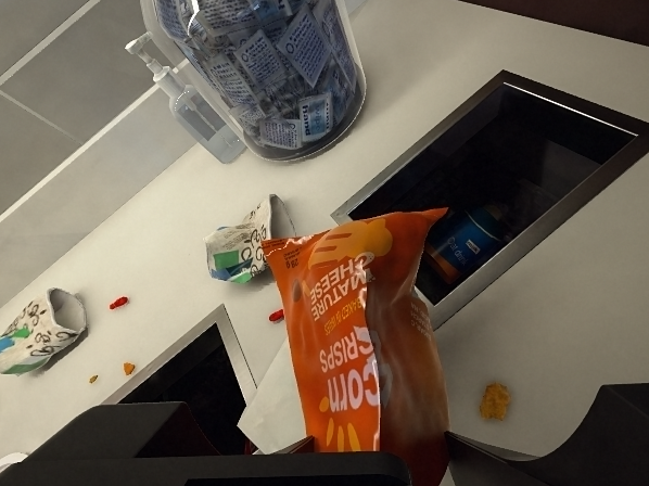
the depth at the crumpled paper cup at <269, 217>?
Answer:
31.5 cm
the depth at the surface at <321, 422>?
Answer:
12.1 cm
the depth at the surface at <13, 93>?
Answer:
42.4 cm
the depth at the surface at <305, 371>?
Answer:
14.8 cm
